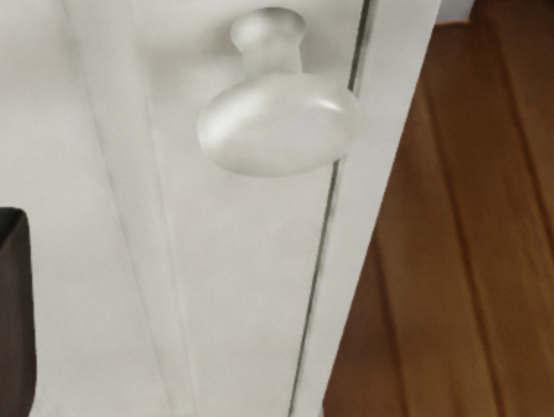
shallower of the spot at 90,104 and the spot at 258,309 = the spot at 90,104
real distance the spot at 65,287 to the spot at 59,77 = 4.7 in
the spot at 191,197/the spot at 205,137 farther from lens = the spot at 191,197
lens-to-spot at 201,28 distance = 6.8 in
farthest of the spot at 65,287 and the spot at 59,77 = the spot at 65,287
